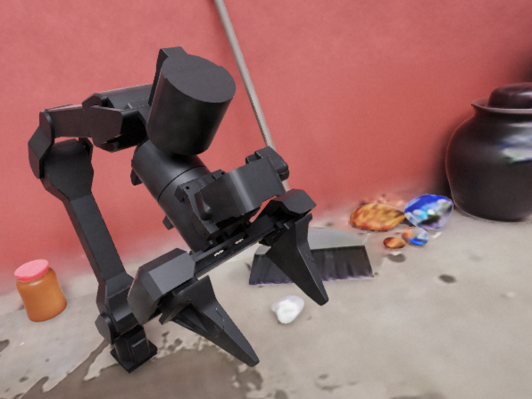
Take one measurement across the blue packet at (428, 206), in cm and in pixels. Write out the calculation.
Physical size ≈ 8.8 cm
Edge pixels: (428, 194), (428, 229)
Size in the image = 229 - 194 = 35 px
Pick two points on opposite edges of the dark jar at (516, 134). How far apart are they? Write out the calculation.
Physical size ≈ 32.9 cm
Edge pixels: (516, 83), (516, 222)
Size in the image = 222 - 83 = 139 px
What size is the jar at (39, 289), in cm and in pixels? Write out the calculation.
Physical size ≈ 13.2 cm
Edge pixels: (29, 261), (51, 318)
Size in the image = sqrt((51 - 29)^2 + (318 - 261)^2) = 61 px
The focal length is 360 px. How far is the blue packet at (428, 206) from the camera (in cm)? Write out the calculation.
Depth = focal length * physical size / size in the image = 360 * 8.8 / 35 = 90.5 cm
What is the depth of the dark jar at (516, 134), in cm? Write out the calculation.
Depth = focal length * physical size / size in the image = 360 * 32.9 / 139 = 85.2 cm
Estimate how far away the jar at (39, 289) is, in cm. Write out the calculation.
Depth = focal length * physical size / size in the image = 360 * 13.2 / 61 = 77.9 cm
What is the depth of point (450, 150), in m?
0.938
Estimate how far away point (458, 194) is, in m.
0.947
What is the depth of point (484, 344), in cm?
57.7
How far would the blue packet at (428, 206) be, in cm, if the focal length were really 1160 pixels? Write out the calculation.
Depth = focal length * physical size / size in the image = 1160 * 8.8 / 35 = 291.7 cm
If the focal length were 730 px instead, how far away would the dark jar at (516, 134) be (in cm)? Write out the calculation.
Depth = focal length * physical size / size in the image = 730 * 32.9 / 139 = 172.8 cm
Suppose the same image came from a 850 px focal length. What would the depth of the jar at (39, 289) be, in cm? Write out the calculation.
Depth = focal length * physical size / size in the image = 850 * 13.2 / 61 = 183.9 cm
